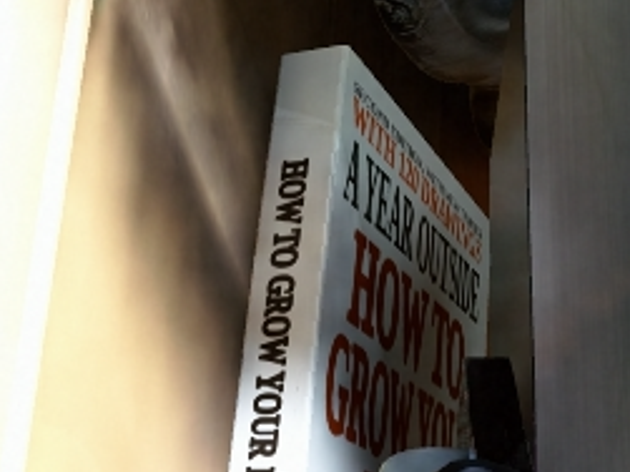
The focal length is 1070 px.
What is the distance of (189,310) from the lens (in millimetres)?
200

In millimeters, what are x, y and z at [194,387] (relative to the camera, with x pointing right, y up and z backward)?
(-22, -28, -200)

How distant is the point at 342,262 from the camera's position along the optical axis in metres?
0.221

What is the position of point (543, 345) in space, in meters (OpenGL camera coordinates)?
(0.032, -0.015, -0.150)

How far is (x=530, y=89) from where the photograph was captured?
162 mm

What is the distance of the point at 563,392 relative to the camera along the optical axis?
0.482 ft

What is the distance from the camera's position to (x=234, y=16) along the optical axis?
0.222 m

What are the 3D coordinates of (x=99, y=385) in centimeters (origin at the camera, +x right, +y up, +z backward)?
(-3.5, -2.4, -17.4)

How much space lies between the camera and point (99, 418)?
17.3 cm

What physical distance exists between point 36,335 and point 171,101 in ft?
0.184

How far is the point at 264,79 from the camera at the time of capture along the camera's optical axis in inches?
9.18

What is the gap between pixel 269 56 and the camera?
0.774ft

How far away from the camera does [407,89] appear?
317mm
